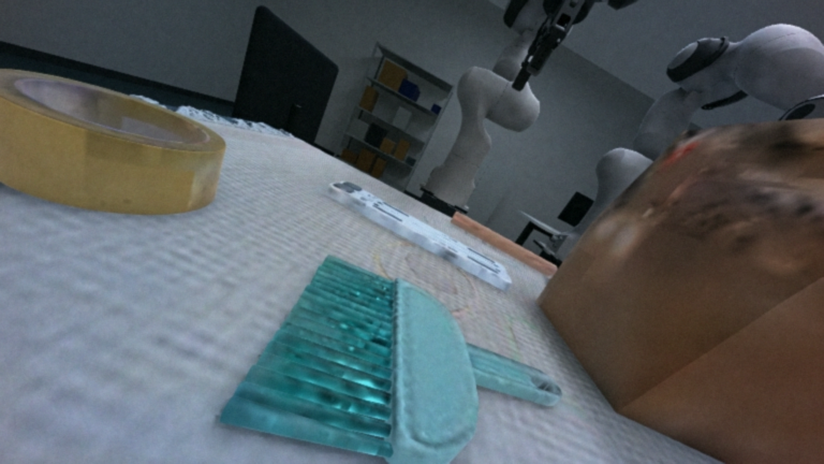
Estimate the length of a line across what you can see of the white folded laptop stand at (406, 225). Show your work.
Real span ≈ 27.5 cm
Edges: (330, 183), (511, 283)
Span in the image = √((511 − 330)² + (283 − 183)²) = 207 px
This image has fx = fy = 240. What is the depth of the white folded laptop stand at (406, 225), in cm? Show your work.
Distance from the camera = focal length × real span ÷ span in the image = 240 × 27.5 ÷ 207 = 31.9 cm
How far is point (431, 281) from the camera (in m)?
0.253
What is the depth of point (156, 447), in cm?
7.3
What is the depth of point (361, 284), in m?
0.179
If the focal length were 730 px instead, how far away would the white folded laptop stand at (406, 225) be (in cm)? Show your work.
Distance from the camera = focal length × real span ÷ span in the image = 730 × 27.5 ÷ 207 = 97.0 cm
